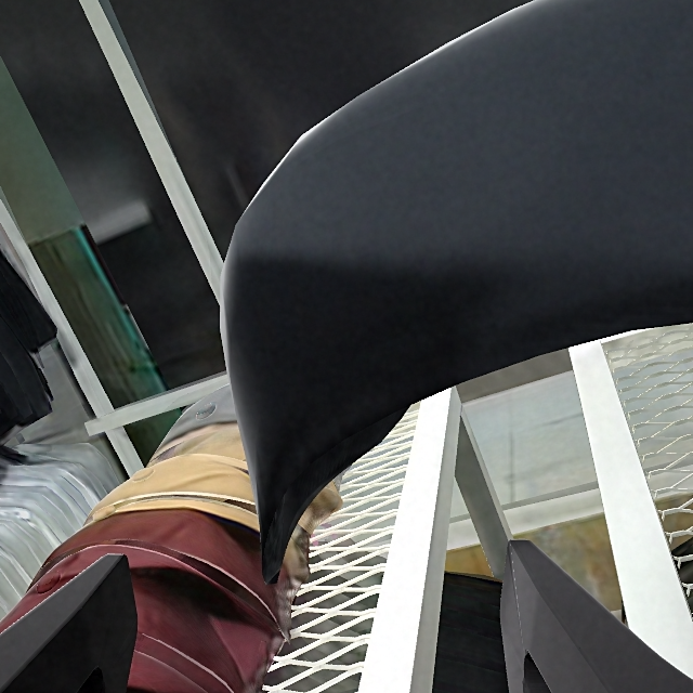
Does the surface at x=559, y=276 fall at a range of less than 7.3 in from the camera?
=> yep
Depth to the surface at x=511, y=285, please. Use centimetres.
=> Around 9.0 cm.
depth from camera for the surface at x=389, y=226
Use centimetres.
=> About 9.4 cm from the camera.
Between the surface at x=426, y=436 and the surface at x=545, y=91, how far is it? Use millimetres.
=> Roughly 661 mm.
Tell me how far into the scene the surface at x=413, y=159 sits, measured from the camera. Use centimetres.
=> 9.6 cm or so.
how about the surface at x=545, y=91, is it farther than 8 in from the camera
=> nope
